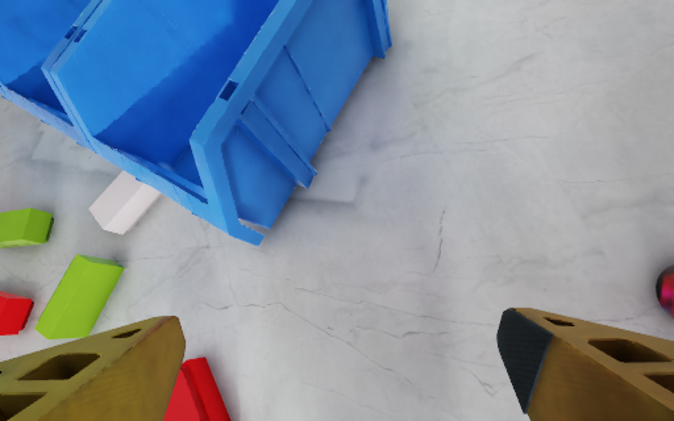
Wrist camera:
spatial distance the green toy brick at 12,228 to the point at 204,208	259 millimeters
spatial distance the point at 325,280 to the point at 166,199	175 millimeters
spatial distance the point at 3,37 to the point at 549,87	456 millimeters
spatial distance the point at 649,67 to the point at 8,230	547 millimeters
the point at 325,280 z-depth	232 millimeters
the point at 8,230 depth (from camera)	308 millimeters
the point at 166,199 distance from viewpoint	297 millimeters
